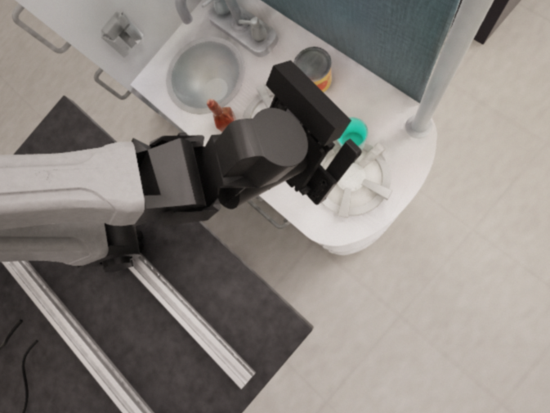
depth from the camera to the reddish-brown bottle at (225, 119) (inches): 26
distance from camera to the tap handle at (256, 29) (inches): 27
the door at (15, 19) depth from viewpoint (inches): 22
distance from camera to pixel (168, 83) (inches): 29
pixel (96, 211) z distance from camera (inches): 12
